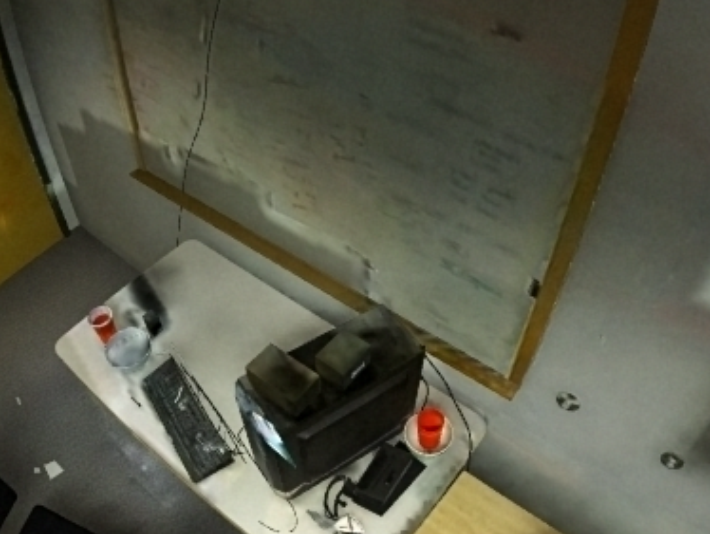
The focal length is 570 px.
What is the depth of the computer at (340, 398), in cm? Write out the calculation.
True size ≈ 51.8 cm
Edge pixels: (250, 446), (424, 355)
Size in the image = √((424 - 250)² + (446 - 355)²) = 196 px
Depth = focal length × true size / size in the image = 570 × 51.8 / 196 = 150.6 cm
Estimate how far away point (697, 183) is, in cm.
96.2
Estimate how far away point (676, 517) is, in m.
1.580
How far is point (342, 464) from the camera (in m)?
1.636
